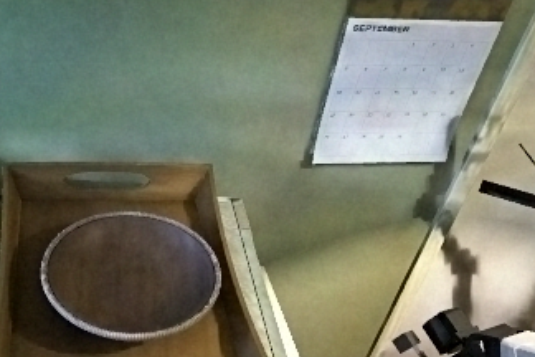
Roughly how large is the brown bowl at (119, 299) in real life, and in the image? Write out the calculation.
Actual size ~ 25.1 cm
Edge pixels: (41, 268), (220, 283)
Apparent size = sqrt((220 - 41)**2 + (283 - 268)**2) = 180 px
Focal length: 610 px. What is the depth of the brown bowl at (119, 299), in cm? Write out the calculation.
Depth = focal length * actual size / apparent size = 610 * 25.1 / 180 = 85.1 cm
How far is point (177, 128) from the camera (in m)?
1.150
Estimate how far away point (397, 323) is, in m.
1.658
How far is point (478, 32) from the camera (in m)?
1.108
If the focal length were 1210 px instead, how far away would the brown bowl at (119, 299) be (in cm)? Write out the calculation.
Depth = focal length * actual size / apparent size = 1210 * 25.1 / 180 = 168.7 cm
